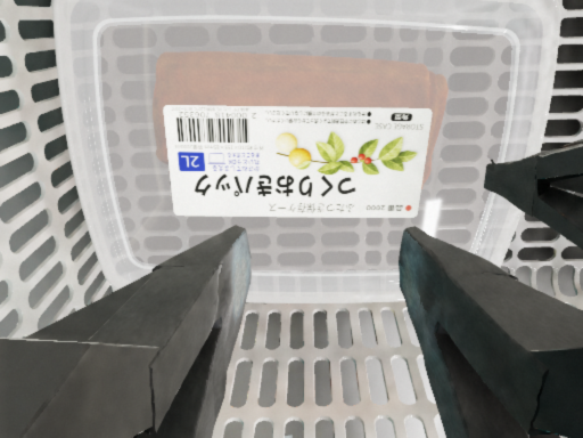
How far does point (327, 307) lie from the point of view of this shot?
It's roughly 34.1 centimetres from the lens.
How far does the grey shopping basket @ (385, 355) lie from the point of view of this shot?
It's roughly 30.4 centimetres from the lens.
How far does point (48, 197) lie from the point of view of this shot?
It's roughly 26.2 centimetres from the lens.
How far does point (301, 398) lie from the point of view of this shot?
It's roughly 40.8 centimetres from the lens.
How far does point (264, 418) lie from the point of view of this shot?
It's roughly 26.9 centimetres from the lens.
